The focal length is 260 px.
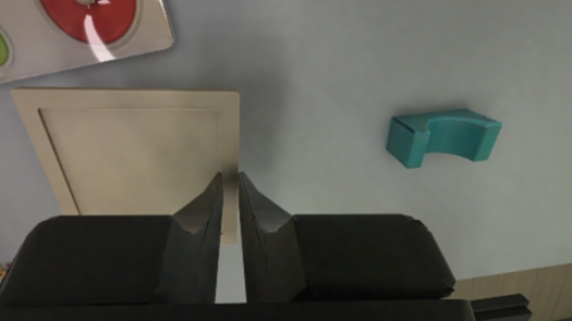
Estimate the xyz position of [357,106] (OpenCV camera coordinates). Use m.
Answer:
(0.052, -0.044, 0.212)

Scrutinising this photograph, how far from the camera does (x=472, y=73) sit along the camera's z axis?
0.217 m

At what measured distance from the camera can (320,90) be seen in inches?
7.87

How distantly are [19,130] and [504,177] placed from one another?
423 mm

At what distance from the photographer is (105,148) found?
125 mm

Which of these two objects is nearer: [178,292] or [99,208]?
[178,292]

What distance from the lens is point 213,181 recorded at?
122 mm

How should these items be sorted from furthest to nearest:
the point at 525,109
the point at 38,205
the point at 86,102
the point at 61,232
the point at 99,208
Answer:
the point at 525,109
the point at 38,205
the point at 99,208
the point at 86,102
the point at 61,232

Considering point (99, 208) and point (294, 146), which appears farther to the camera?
point (294, 146)

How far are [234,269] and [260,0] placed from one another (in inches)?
10.25

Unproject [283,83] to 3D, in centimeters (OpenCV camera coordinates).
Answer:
(-0.5, -5.8, 19.1)

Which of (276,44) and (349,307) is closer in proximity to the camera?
(349,307)

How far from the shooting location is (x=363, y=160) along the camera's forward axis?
0.240 m

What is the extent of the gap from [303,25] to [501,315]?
44.2 cm

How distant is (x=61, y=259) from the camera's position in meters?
0.028

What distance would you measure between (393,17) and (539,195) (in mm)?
242

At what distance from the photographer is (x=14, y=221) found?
20.3 cm

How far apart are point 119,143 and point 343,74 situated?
0.520 feet

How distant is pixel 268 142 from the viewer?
21.3cm

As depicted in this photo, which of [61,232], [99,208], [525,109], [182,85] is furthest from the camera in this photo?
[525,109]

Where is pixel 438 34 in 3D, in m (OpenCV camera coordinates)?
(0.101, -0.088, 0.197)

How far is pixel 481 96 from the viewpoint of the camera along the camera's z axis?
0.751 feet

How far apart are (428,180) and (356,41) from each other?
15.0 centimetres
